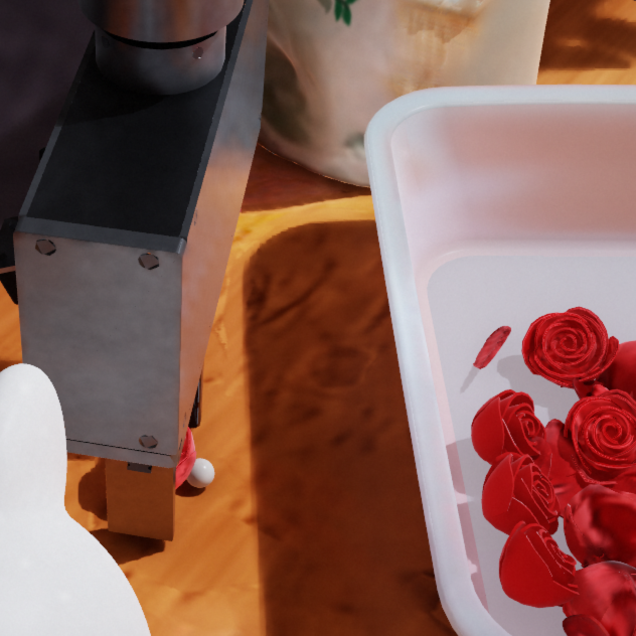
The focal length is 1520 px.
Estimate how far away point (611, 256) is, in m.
0.661
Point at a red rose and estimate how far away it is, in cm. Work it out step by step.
Location: (576, 350)
Endpoints: (536, 374), (600, 319)
Apparent size = √((600 - 536)² + (374 - 319)²) = 84 px
Actual size ≈ 3.4 cm
Depth = focal length · actual size / apparent size = 1520 · 3.4 / 84 = 61.5 cm
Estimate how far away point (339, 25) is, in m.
0.629
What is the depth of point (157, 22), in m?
0.405
